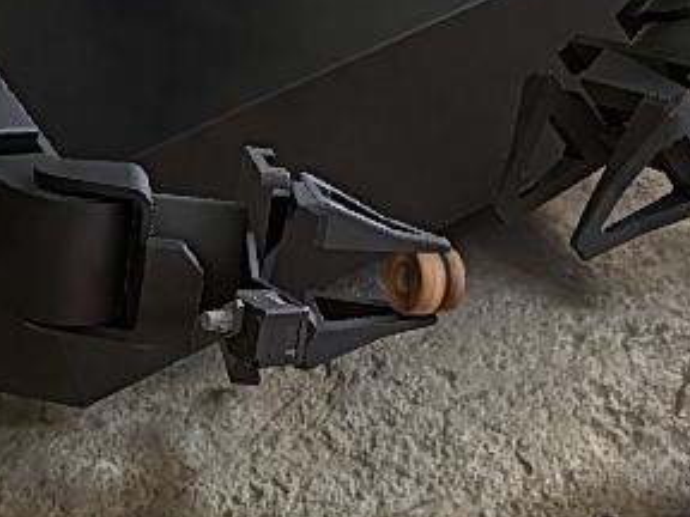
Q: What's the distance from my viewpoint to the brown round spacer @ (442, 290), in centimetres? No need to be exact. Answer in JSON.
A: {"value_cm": 59}
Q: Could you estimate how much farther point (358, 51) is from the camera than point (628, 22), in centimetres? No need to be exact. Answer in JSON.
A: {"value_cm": 12}
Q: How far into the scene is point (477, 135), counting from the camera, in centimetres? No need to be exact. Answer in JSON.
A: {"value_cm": 88}
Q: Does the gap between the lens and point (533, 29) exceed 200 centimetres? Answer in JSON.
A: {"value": false}
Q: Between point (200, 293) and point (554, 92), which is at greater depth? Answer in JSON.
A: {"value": "point (554, 92)"}
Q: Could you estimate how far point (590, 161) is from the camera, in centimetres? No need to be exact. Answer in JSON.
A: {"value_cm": 66}
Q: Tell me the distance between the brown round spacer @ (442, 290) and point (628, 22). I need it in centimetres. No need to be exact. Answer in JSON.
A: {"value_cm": 18}
